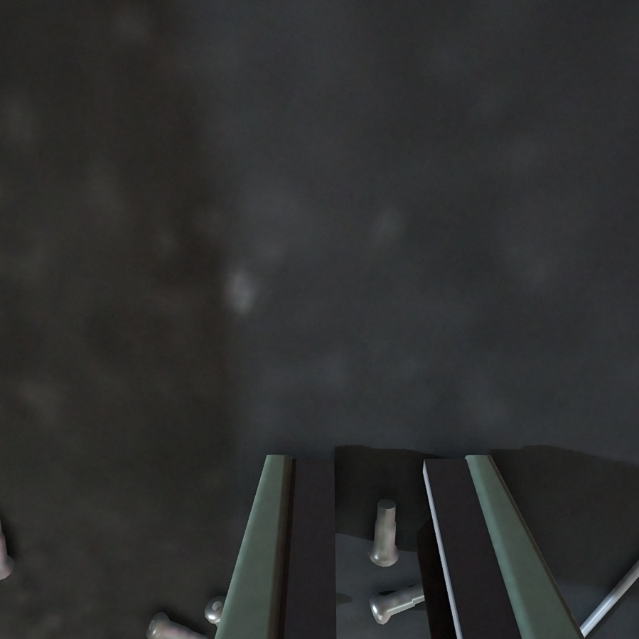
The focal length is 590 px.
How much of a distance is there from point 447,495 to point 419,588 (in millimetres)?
40

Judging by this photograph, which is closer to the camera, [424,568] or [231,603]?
[231,603]

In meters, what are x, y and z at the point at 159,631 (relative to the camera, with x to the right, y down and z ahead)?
(-0.035, 0.069, 0.125)

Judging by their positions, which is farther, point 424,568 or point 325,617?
point 424,568

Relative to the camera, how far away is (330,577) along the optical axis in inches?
3.17

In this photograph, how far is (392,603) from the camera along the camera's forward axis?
123 millimetres

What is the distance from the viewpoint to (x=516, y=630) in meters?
0.073

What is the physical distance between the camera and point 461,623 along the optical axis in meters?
0.074

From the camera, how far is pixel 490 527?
8.8 cm

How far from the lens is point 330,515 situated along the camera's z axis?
0.300ft

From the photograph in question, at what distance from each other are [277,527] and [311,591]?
1.2 cm

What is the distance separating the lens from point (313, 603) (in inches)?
3.02

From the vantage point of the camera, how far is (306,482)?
0.323ft

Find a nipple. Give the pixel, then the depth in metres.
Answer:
(384, 554), 0.115 metres

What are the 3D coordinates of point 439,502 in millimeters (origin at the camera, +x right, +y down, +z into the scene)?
(20, 31, 94)
